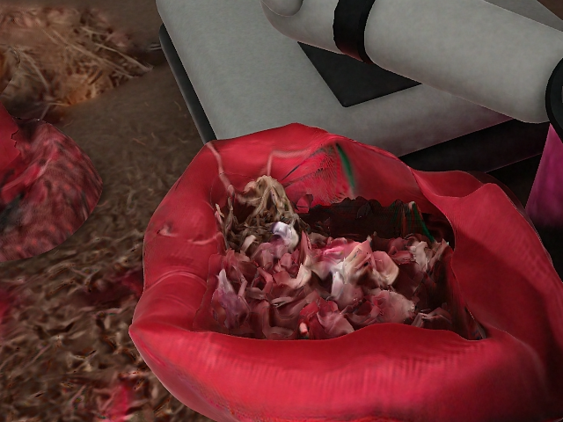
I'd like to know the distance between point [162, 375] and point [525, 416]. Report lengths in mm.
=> 249
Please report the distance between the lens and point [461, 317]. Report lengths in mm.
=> 502
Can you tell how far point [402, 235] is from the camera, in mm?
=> 617
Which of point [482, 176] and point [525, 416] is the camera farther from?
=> point [482, 176]
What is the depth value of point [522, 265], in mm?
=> 477
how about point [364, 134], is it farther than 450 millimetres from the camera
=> Yes.
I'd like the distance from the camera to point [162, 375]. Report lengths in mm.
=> 469
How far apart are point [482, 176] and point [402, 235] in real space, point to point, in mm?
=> 108
